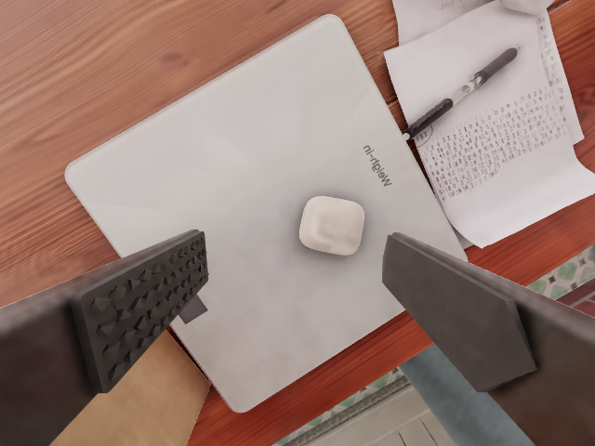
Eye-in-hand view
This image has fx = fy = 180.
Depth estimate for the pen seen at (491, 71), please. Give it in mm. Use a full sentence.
The distance from the camera to the pen seen at (491, 71) comes out to 168 millimeters.

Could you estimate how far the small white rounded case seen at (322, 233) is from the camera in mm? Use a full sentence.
The small white rounded case seen at (322, 233) lies at roughly 137 millimeters from the camera.

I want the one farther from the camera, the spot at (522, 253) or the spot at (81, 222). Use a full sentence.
Ranking the spot at (522, 253) and the spot at (81, 222) by depth, the farther comes out as the spot at (522, 253).

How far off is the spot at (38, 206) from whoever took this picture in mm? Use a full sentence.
Along the camera's viewing axis, the spot at (38, 206) is 170 millimeters out.

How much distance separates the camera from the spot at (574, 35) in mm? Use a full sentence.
In camera coordinates, the spot at (574, 35) has a depth of 188 millimeters.

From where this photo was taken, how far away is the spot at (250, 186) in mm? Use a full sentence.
The estimated depth of the spot at (250, 186) from the camera is 156 millimeters.

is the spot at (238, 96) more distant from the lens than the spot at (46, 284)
No.

